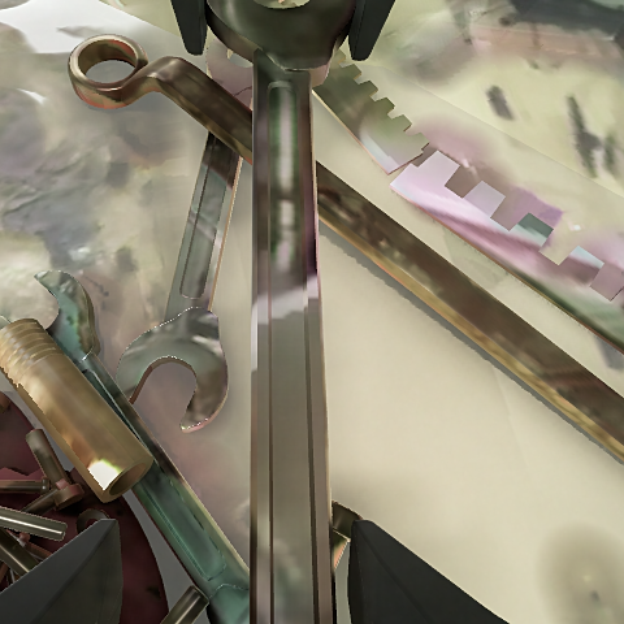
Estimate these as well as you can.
[request] Relative to the gripper, where exactly is the open end wrench at pixel column 202, row 243: left/right, above/below, ahead/behind?
A. 1.1 centimeters to the left, 2.6 centimeters up and 11.6 centimeters forward
B. 1.1 centimeters to the left, 2.6 centimeters down and 11.6 centimeters forward
[reply] A. 1.1 centimeters to the left, 2.6 centimeters up and 11.6 centimeters forward
[request] Check which is nearer my gripper tips — the beige threaded pipe or the toothed metal strip at pixel column 363, row 128.
A. the toothed metal strip
B. the beige threaded pipe
[reply] B. the beige threaded pipe
[request] lateral/vertical alignment correction for the rusty ring wrench at pixel column 372, row 234
A. 4.2 centimeters to the right and 3.1 centimeters up
B. 4.2 centimeters to the right and 3.1 centimeters down
C. 4.2 centimeters to the left and 3.1 centimeters up
D. 4.2 centimeters to the left and 3.1 centimeters down
[reply] A. 4.2 centimeters to the right and 3.1 centimeters up
[request] distance left right from fingers to the silver open end wrench at pixel column 285, row 323?
[reply] 0.8 centimeters to the right.
